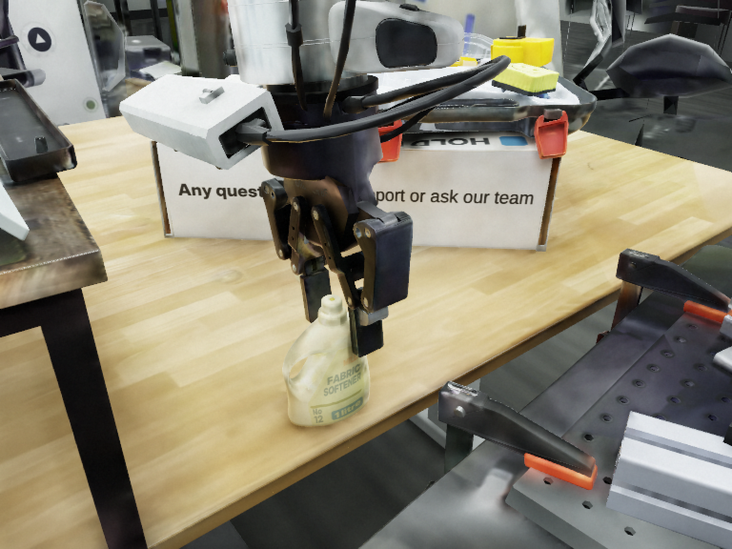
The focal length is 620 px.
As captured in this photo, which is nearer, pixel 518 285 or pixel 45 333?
pixel 45 333

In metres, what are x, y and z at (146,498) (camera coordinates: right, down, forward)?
(-0.137, 0.140, 0.389)

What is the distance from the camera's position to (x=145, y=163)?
919mm

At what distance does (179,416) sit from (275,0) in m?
0.293

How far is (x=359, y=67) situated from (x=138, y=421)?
29.4cm

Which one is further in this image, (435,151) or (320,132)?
(435,151)

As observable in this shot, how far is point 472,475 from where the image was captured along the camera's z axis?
400mm

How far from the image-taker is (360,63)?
327 millimetres

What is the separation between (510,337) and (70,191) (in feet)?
2.010

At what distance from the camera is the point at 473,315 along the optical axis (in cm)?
56.9

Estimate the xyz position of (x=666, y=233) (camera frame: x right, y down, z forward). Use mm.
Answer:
(345, -46, 717)

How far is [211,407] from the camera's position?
0.462 m

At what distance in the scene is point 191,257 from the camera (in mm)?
665

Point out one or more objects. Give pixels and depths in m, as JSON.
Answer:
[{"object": "cream colored bottle", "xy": [341, 390], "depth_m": 0.434}]

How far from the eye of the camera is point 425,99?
25.1 cm

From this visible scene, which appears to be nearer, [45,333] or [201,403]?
[45,333]

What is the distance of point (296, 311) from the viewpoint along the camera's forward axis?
575 millimetres

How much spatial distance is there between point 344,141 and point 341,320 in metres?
0.122
